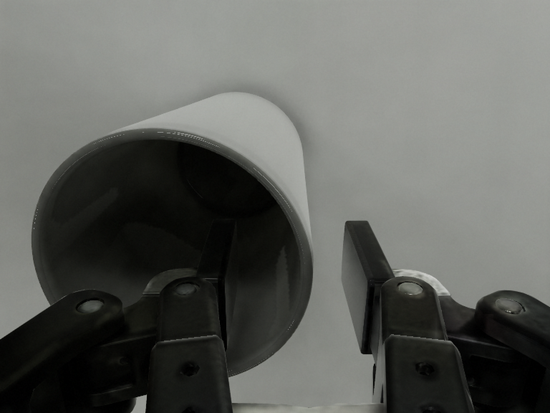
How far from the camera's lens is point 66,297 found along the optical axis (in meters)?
0.096

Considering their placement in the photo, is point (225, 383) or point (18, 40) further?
point (18, 40)

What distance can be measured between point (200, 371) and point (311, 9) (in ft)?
0.656

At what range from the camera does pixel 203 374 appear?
2.73 inches

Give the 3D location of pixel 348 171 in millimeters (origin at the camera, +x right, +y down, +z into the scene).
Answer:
(40, -19, 255)

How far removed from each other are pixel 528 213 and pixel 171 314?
0.747ft

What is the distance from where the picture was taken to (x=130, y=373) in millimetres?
96

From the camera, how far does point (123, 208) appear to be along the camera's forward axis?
190 mm

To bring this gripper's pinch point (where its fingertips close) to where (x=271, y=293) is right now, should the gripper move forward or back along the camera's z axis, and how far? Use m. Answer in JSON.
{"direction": "forward", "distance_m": 0.025}

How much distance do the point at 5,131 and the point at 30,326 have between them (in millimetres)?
219

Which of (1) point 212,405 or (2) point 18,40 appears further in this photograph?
(2) point 18,40

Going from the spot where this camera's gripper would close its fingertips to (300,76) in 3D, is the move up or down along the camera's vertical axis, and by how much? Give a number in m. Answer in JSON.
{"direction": "up", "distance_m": 0.079}

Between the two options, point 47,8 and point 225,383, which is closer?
point 225,383

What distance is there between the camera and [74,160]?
0.419 ft

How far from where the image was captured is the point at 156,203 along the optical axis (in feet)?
0.714

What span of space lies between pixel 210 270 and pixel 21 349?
1.66 inches

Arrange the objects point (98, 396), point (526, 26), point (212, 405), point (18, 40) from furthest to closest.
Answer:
point (18, 40)
point (526, 26)
point (98, 396)
point (212, 405)

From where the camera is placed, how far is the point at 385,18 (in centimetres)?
22.5

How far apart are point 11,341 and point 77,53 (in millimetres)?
201

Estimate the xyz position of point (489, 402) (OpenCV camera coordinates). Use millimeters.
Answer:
(44, 40, 96)

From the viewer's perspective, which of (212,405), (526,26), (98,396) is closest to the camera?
(212,405)

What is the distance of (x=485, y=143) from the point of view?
0.243 m

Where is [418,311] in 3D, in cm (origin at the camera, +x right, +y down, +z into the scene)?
(2.8, 2.1, 9.2)

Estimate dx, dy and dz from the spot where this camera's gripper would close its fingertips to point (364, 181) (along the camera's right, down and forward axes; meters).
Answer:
(0.044, -0.026, 0.110)

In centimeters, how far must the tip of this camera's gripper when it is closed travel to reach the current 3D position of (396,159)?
12.6

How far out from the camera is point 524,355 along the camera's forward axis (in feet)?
0.299

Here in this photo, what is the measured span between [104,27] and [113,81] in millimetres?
27
